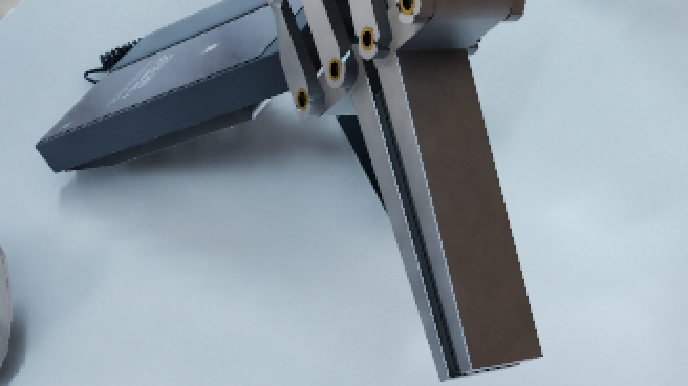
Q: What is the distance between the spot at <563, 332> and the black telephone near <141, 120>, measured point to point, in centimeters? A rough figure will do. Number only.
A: 23
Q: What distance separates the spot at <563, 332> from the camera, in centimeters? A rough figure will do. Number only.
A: 49
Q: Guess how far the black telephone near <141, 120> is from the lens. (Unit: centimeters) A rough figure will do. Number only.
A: 57
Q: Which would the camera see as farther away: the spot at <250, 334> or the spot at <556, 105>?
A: spot at <556, 105>
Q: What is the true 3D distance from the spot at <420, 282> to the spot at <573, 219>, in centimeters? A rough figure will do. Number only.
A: 28
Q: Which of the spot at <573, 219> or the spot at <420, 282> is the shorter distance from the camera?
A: spot at <420, 282>
